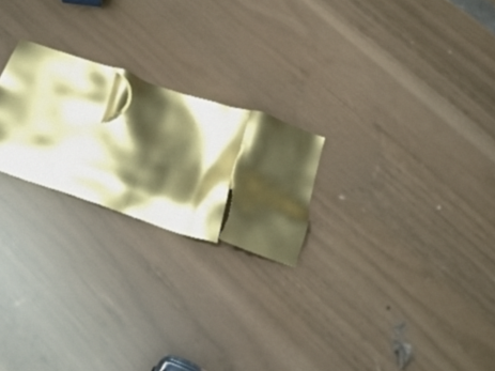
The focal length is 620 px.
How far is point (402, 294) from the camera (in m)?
0.344
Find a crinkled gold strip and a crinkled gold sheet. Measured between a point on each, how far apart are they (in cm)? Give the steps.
Crinkled gold strip: at (133, 167), depth ≈ 35.2 cm
Crinkled gold sheet: at (87, 95), depth ≈ 36.9 cm
Gap in the image plane ≈ 5.0 cm
Depth gap = 36.9 - 35.2 = 1.7 cm
Straight-line distance = √(gap in the image plane² + depth gap²) = √(5.0² + 1.7²) = 5.3 cm
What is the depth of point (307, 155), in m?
0.370
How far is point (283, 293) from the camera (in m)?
0.339
